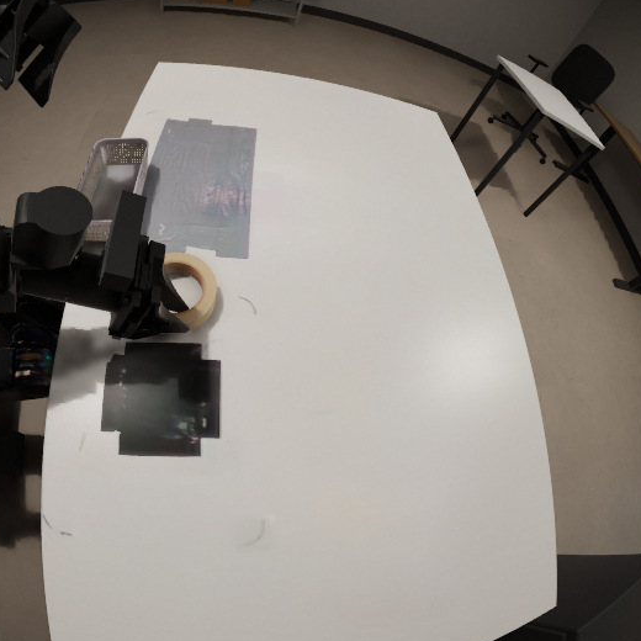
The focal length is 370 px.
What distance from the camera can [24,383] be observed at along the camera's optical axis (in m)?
0.525

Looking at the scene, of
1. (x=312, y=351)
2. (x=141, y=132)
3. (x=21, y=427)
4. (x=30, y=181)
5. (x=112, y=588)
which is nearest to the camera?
(x=112, y=588)

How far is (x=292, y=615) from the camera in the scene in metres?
0.346

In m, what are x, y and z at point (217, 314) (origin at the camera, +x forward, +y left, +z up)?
(0.483, 0.137, 0.007)

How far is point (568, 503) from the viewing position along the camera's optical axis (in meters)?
1.379

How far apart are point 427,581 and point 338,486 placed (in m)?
0.195

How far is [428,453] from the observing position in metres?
0.486

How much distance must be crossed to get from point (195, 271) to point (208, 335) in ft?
0.291

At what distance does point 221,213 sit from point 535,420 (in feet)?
2.096

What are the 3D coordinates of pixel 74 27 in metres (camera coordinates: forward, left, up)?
(0.272, 0.286, 0.350)

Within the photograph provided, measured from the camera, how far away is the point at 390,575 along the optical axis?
0.398 m

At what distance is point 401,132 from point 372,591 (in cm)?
91.3

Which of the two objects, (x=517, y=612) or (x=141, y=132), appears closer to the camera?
(x=517, y=612)

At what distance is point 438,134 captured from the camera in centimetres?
86.1

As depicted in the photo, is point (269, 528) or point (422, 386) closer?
point (269, 528)

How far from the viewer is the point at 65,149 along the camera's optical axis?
54.85 inches

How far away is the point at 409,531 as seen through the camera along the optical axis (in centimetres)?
43.1

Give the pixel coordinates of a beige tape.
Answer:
[170, 261]
